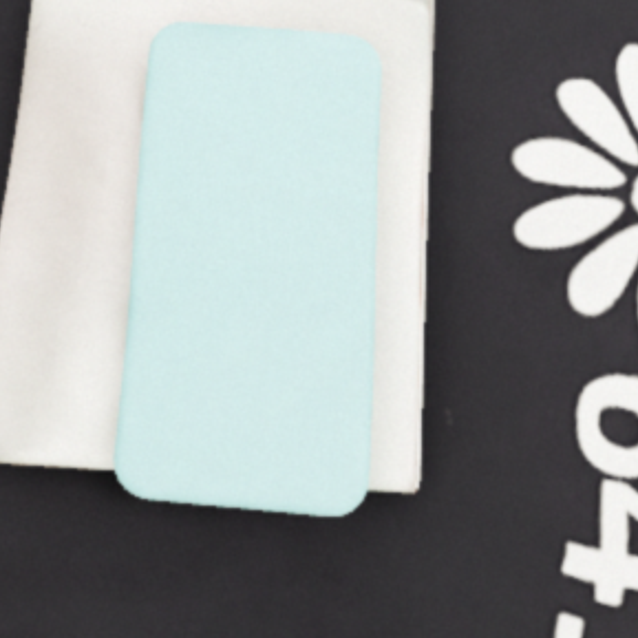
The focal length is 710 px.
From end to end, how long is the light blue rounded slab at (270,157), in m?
0.140 metres
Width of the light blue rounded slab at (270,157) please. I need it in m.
0.069 metres
